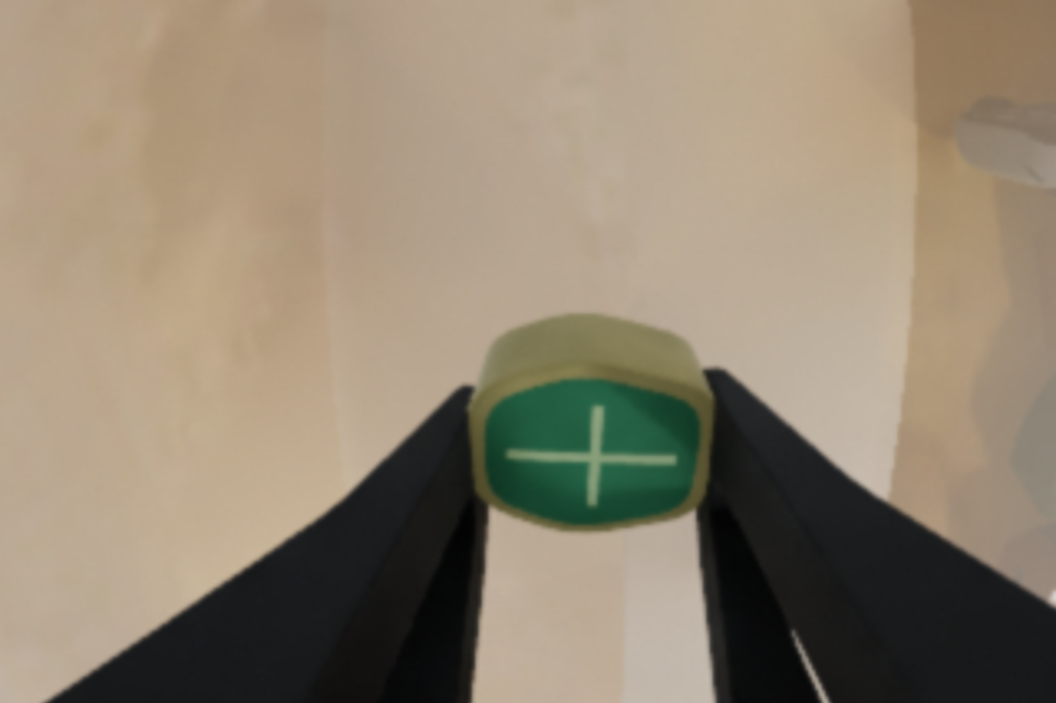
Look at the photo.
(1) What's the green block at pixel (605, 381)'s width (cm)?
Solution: 3 cm.
